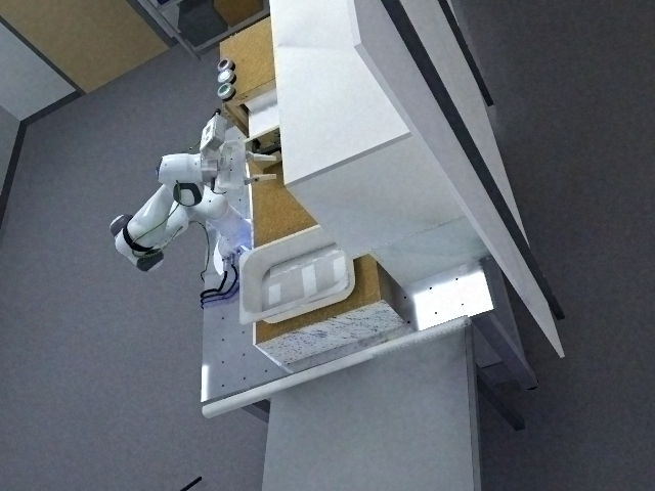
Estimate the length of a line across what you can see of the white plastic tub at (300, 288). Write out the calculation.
Physical size ≈ 28.2 cm
Edges: (278, 239), (303, 313)
Size in the image = √((303 - 278)² + (313 - 239)²) = 78 px
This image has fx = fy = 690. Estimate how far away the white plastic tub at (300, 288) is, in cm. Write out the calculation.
Distance = focal length · physical size / size in the image = 690 · 28.2 / 78 = 249.5 cm
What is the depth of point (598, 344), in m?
2.791
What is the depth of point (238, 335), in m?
2.658
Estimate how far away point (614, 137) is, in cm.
324.6
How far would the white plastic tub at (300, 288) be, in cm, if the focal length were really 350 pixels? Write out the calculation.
Distance = focal length · physical size / size in the image = 350 · 28.2 / 78 = 126.5 cm
